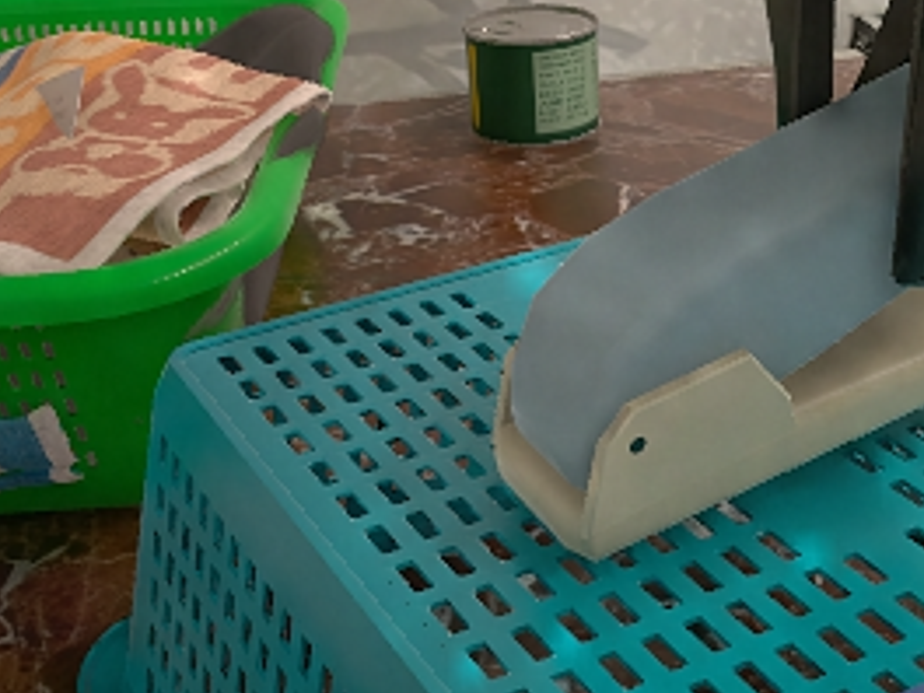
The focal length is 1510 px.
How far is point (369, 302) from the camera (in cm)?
40.1
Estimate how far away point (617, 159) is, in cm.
80.0
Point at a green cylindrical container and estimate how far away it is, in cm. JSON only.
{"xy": [558, 54], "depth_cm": 79.8}
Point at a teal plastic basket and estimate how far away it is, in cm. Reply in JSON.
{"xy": [215, 446], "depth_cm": 34.4}
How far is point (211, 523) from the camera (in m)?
0.344
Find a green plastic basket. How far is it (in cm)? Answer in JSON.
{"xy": [103, 337], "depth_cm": 46.5}
